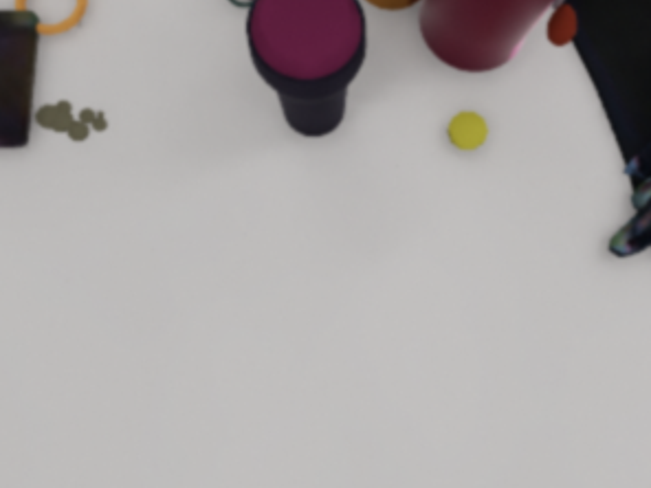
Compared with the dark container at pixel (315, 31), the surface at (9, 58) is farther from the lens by 116 mm.
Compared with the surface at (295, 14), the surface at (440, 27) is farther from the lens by 87 mm.
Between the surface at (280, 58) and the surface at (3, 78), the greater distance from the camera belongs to the surface at (3, 78).
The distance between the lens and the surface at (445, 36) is 337 mm.
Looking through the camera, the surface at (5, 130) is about 357 mm away.
